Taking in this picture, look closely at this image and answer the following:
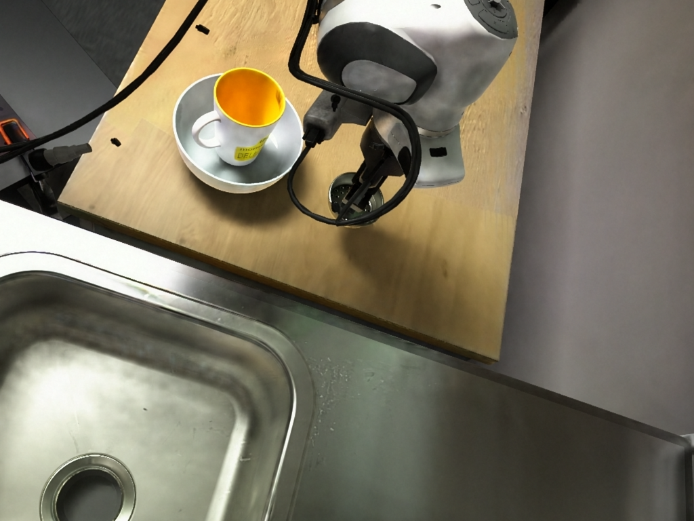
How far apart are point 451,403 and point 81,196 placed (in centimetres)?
57.2

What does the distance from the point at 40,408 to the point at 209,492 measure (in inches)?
10.08

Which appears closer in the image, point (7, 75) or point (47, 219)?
point (47, 219)

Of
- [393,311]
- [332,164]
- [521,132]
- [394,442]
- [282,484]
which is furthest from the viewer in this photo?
[521,132]

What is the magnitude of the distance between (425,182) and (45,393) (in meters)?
0.589

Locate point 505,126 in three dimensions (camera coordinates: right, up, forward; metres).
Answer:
(0.283, 0.240, 1.077)

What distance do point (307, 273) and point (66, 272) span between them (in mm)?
307

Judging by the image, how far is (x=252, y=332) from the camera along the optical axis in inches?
31.05

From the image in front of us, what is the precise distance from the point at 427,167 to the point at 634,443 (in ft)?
1.974

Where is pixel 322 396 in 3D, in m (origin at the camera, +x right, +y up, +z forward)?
(-0.032, -0.179, 0.791)

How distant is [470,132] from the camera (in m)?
1.044

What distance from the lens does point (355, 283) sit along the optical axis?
0.862 m

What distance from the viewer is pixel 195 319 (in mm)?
771

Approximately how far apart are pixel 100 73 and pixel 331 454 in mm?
677

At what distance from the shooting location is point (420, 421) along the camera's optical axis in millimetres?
824

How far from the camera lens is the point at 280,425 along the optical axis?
0.790 m

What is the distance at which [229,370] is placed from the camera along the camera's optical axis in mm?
894

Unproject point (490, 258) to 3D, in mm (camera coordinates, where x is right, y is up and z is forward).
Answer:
(228, 3, 958)

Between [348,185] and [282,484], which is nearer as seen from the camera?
[282,484]

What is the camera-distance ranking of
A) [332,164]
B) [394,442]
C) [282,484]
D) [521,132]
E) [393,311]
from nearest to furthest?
[282,484] → [394,442] → [393,311] → [332,164] → [521,132]

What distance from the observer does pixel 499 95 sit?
110.2 centimetres

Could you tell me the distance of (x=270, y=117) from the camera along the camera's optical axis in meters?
0.822

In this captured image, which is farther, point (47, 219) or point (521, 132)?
point (521, 132)
